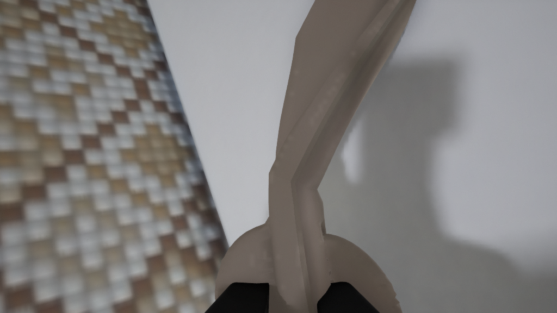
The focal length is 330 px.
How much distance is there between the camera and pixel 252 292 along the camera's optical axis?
0.07 meters

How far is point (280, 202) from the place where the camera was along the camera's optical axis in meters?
0.07

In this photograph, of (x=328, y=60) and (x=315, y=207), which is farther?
(x=328, y=60)

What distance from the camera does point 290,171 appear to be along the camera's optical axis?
71 millimetres

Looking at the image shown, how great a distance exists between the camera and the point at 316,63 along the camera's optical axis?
11.1 cm

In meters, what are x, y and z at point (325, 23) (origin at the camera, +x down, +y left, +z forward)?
(-0.047, -0.016, 0.115)

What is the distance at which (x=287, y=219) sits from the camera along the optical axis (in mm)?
67

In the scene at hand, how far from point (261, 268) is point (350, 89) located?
0.05 meters

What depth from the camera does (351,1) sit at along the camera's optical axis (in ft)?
0.36

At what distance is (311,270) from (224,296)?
18 mm

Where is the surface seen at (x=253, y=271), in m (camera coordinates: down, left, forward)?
(0.025, 0.005, 0.071)

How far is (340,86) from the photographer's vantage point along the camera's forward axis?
0.260 feet

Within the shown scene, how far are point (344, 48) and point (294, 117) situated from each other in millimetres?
27

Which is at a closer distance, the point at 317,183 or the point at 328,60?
the point at 317,183

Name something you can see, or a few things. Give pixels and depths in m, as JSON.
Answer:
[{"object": "taupe fabric", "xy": [336, 54], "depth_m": 0.106}]

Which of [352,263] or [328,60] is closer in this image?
[352,263]

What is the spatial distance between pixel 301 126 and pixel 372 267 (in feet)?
0.12

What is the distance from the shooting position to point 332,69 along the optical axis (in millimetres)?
105
